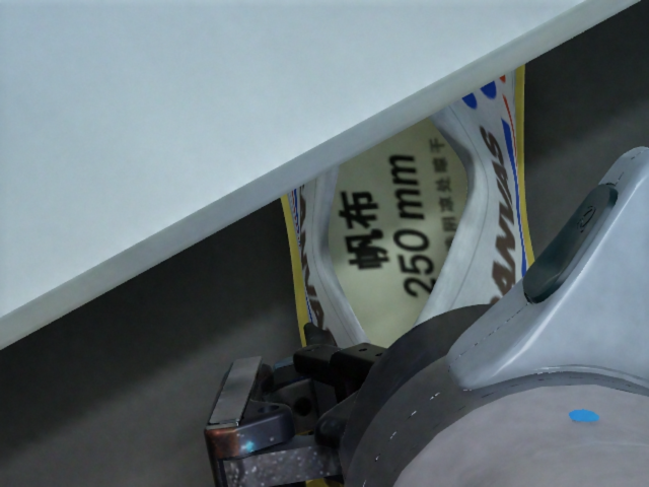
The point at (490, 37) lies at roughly 57.3 centimeters from the camera.
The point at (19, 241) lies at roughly 54.9 centimeters from the camera.
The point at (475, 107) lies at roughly 73.0 centimeters from the camera.
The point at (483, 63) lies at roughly 57.4 centimeters from the camera.
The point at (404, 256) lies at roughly 75.1 centimeters from the camera.
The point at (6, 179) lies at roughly 55.8 centimeters from the camera.
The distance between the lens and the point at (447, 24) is 57.5 centimeters.
